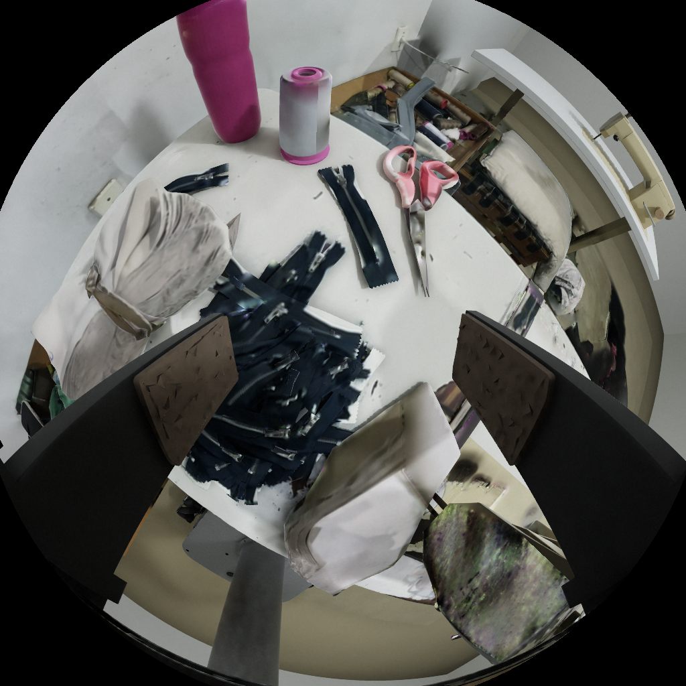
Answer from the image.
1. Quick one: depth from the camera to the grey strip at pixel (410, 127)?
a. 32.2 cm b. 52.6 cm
b.
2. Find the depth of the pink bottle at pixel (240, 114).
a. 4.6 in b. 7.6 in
b.
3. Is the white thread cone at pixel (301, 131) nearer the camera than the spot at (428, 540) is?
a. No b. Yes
a.
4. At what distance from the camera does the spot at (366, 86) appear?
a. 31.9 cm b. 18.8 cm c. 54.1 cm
c.
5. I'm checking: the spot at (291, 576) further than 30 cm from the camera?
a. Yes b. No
a.
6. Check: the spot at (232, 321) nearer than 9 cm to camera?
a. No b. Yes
a.
